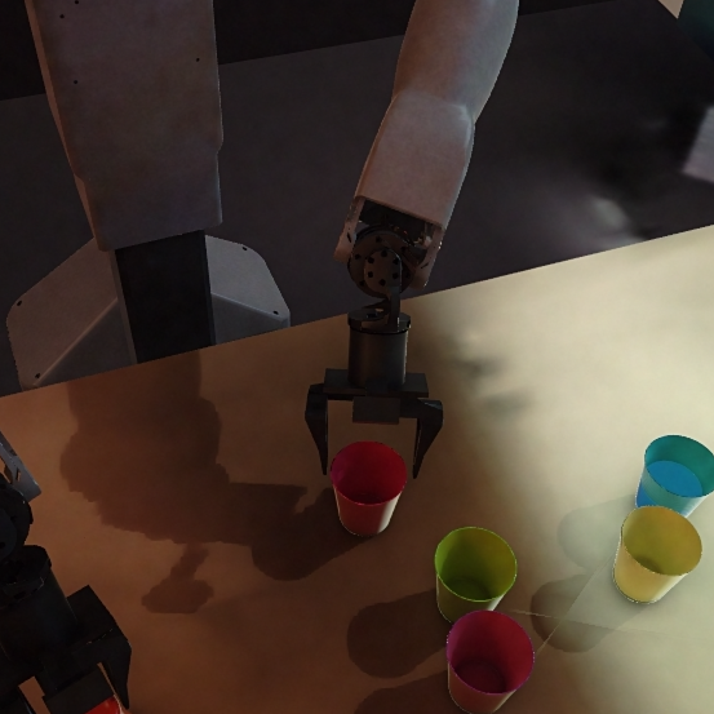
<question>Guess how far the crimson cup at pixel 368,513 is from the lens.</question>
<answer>92.3 cm</answer>
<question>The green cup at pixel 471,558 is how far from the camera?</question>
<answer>92.3 cm</answer>
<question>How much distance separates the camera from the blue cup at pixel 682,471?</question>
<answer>99.4 cm</answer>
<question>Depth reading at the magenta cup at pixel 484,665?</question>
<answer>88.8 cm</answer>
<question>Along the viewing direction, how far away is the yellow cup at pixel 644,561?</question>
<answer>96.9 cm</answer>
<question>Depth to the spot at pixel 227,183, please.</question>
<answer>249.8 cm</answer>
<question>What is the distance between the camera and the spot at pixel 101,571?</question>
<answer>93.7 cm</answer>
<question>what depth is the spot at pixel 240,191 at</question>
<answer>247.9 cm</answer>
